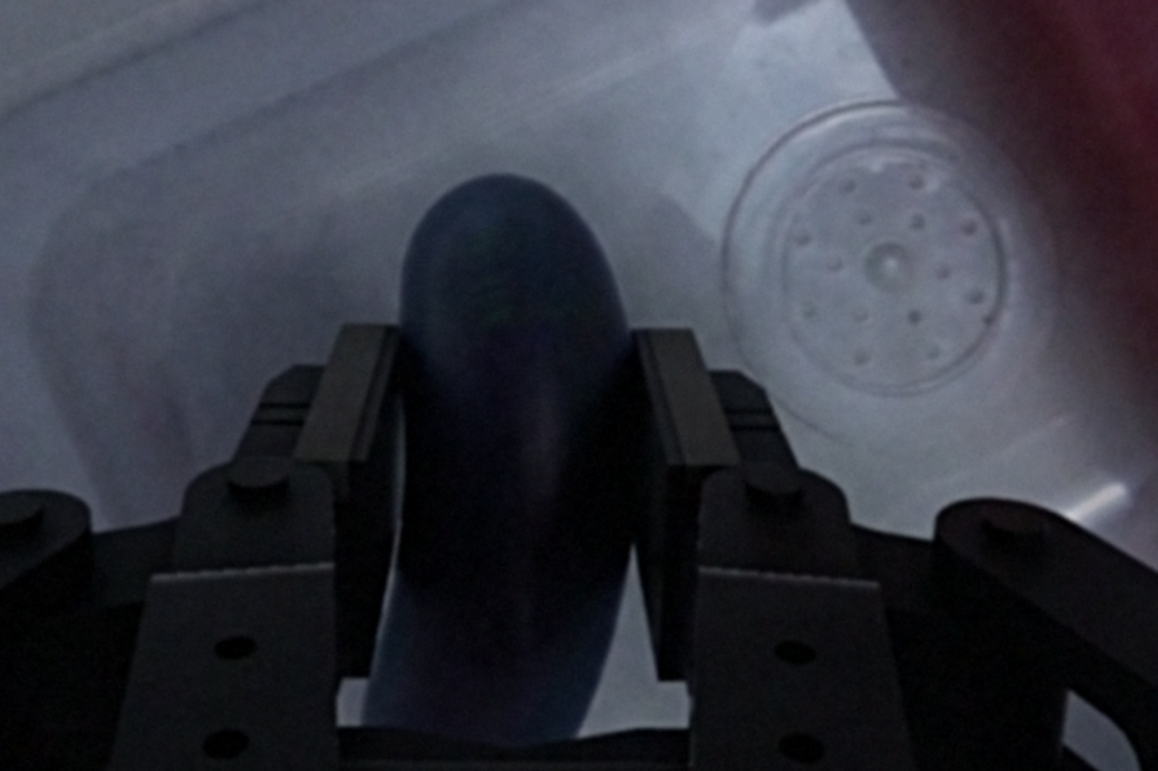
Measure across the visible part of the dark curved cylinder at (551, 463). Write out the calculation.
Actual size ≈ 2.4 cm
Edge pixels: (405, 450), (636, 471)
Size in pixels = √((636 - 405)² + (471 - 450)²) = 232 px
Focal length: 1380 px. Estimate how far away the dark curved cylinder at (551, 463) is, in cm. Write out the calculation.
Depth = focal length · actual size / size in pixels = 1380 · 2.4 / 232 = 14.3 cm
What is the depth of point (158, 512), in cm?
21.7
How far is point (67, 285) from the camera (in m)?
0.218
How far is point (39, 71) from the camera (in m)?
0.169
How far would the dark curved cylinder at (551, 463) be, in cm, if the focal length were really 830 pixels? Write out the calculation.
Depth = focal length · actual size / size in pixels = 830 · 2.4 / 232 = 8.6 cm
